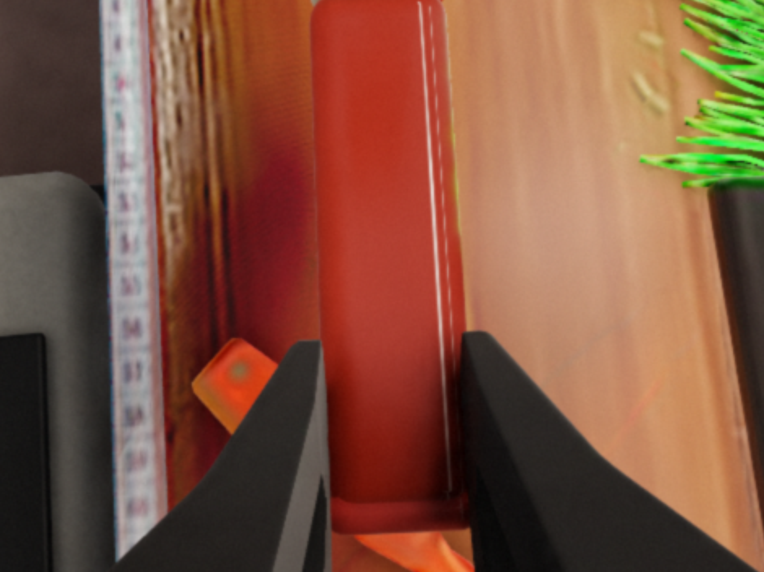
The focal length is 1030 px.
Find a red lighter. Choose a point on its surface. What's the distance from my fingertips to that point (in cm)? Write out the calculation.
Where the fingertips would meet: at (392, 376), depth ≈ 11.8 cm
Red lighter: at (386, 88), depth ≈ 12.5 cm
Forward = object depth - fingertip depth = 12.5 - 11.8 = 0.7 cm
Right of the fingertips ≈ -0.1 cm
Down from the fingertips ≈ -3.4 cm
Straight-line distance = √(forward² + right² + down²) = √(0.7² + (-0.1)² + (-3.4)²) = 3.5 cm
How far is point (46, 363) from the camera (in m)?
0.784
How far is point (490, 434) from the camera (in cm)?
9.2
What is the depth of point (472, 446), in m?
0.107
